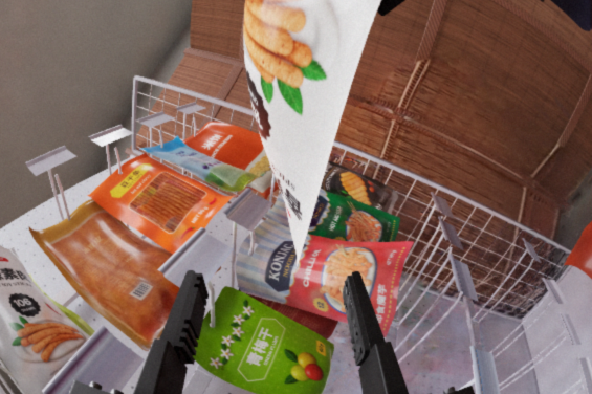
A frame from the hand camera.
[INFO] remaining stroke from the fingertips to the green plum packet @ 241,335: 9.8 centimetres.
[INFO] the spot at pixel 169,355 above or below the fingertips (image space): Below.
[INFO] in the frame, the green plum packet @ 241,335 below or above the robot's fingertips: Below.
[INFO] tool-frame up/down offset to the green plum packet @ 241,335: Down 22.8 centimetres.
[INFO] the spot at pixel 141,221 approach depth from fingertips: 23.6 centimetres.
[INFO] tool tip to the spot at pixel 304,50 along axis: 2.8 centimetres.
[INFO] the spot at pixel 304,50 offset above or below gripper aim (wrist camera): Up 9.3 centimetres.
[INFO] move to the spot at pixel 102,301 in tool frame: Left 22.1 centimetres, down 17.0 centimetres, forward 8.7 centimetres.
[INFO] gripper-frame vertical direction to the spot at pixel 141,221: Down.
